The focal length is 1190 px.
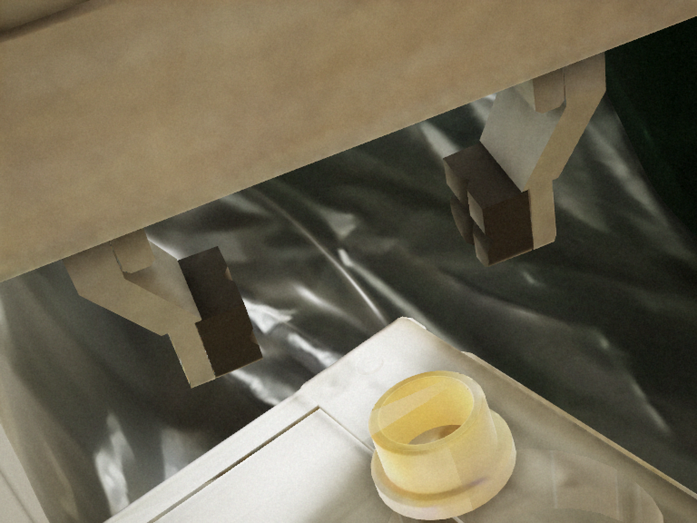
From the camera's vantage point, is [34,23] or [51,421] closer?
[34,23]

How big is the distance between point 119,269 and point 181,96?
0.038 meters

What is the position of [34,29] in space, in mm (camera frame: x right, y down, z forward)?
(-41, -31, 156)

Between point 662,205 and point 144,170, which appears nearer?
point 144,170

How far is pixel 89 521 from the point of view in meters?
0.954

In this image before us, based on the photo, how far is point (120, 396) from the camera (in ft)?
2.926

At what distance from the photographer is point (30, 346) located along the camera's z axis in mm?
983

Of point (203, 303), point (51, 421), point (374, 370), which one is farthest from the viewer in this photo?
point (51, 421)

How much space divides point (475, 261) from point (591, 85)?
2.242 ft

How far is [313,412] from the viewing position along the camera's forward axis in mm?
310

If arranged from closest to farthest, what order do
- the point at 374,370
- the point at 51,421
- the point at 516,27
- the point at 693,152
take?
the point at 516,27, the point at 374,370, the point at 51,421, the point at 693,152

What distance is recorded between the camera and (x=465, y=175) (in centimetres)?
22.5

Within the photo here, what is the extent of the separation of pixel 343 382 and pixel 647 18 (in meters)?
0.150

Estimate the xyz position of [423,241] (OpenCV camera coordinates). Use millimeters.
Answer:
(57, -15, 897)

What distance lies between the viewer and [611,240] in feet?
3.056

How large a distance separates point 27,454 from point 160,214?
94.2 cm

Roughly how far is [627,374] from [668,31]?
357 millimetres

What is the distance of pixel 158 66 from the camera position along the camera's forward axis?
16.5 centimetres

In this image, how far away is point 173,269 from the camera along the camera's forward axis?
21.7cm

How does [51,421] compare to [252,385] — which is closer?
[252,385]

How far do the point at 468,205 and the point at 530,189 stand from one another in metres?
0.015

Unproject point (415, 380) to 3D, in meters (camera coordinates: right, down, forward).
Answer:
(0.016, 0.028, 0.277)

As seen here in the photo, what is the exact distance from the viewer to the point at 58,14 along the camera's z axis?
0.158 m
